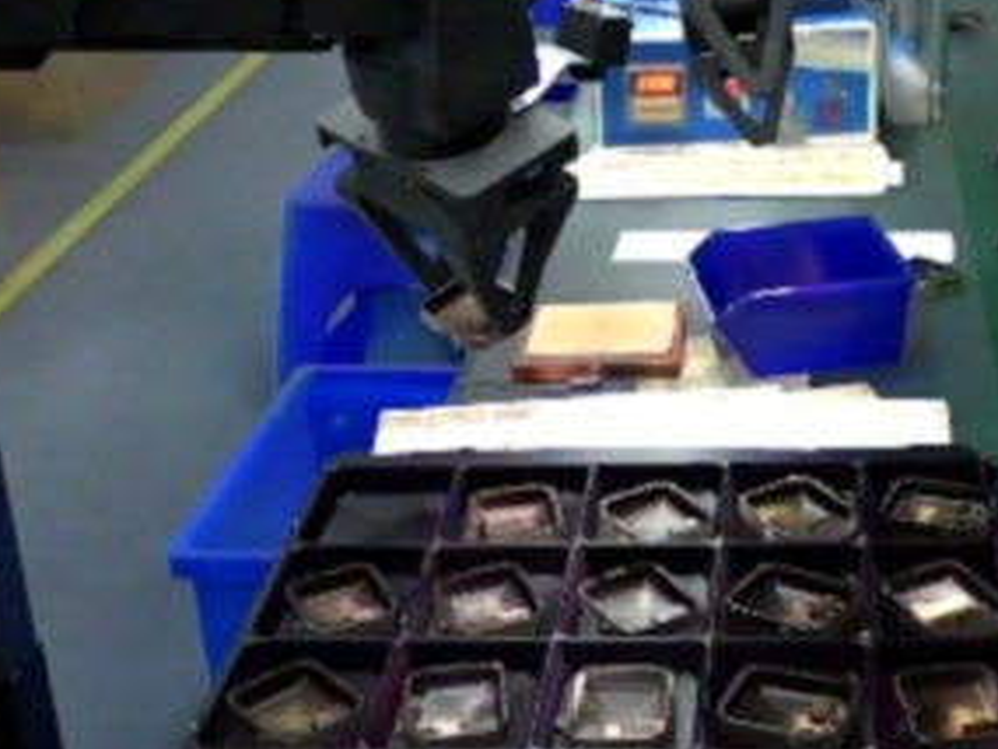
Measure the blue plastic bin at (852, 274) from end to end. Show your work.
True size: about 13.9 cm
Endpoints: (703, 307), (917, 285)
Size in pixels = sqrt((917 - 703)^2 + (307 - 285)^2) = 215 px
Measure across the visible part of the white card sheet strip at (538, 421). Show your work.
True size: about 24.2 cm
Endpoints: (378, 433), (783, 405)
Size in pixels = sqrt((783 - 378)^2 + (433 - 405)^2) = 406 px
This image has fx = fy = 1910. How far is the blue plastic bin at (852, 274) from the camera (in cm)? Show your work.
Distance = focal length * true size / size in pixels = 1910 * 13.9 / 215 = 123.5 cm
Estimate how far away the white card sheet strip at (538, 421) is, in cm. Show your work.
Distance = focal length * true size / size in pixels = 1910 * 24.2 / 406 = 113.8 cm
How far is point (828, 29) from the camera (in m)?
1.532
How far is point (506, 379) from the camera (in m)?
1.212
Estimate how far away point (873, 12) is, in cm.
202.3
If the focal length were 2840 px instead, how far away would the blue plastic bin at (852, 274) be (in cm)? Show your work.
Distance = focal length * true size / size in pixels = 2840 * 13.9 / 215 = 183.6 cm
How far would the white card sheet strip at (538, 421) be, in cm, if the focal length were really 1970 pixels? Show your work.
Distance = focal length * true size / size in pixels = 1970 * 24.2 / 406 = 117.4 cm
